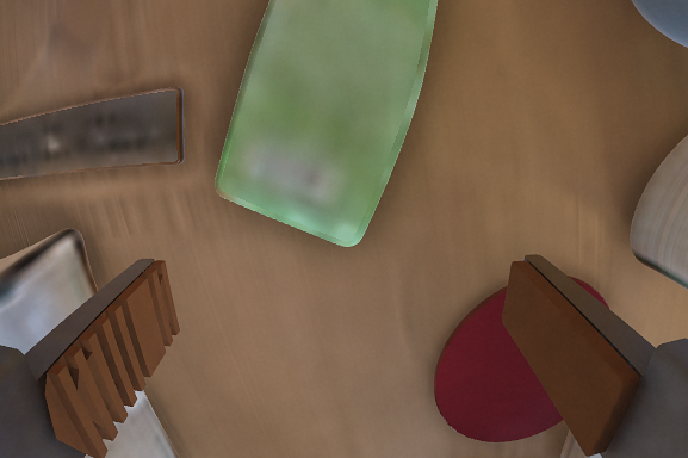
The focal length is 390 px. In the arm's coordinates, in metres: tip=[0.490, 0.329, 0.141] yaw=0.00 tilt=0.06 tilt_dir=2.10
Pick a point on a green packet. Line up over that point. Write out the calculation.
Green packet: at (345, 121)
Going straight down, the gripper lands at: (345, 232)
Gap right in the image ≈ 0.000 m
Gap up in the image ≈ 0.033 m
Image right, in the arm's axes = (cos(yaw), sin(yaw)) = (cos(0.00), sin(0.00)) = (1.000, 0.000)
Image up, in the arm's axes = (-sin(yaw), cos(yaw)) = (0.000, 1.000)
Move = gap right * image right + gap up * image up = 0.000 * (1.000, 0.000) + 0.033 * (0.000, 1.000) = (0.000, 0.033) m
New position = tip + move = (0.490, 0.329) + (0.000, 0.033) = (0.490, 0.362) m
Distance to move = sqrt(0.000^2 + 0.033^2) = 0.033 m
Lined up to begin with (within 0.02 m)? 0.033 >= 0.02, so no
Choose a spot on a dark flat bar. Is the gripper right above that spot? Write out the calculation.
Dark flat bar: at (64, 131)
Going straight down, the gripper lands at: (345, 232)
Gap right in the image ≈ -0.105 m
Gap up in the image ≈ 0.037 m
Image right, in the arm's axes = (cos(yaw), sin(yaw)) = (cos(0.00), sin(0.00)) = (1.000, 0.000)
Image up, in the arm's axes = (-sin(yaw), cos(yaw)) = (0.000, 1.000)
Move = gap right * image right + gap up * image up = -0.105 * (1.000, 0.000) + 0.037 * (0.000, 1.000) = (-0.105, 0.037) m
New position = tip + move = (0.490, 0.329) + (-0.105, 0.037) = (0.385, 0.366) m
Distance to move = sqrt((-0.105)^2 + 0.037^2) = 0.111 m
Lined up (within 0.02 m)? 0.111 >= 0.02, so no
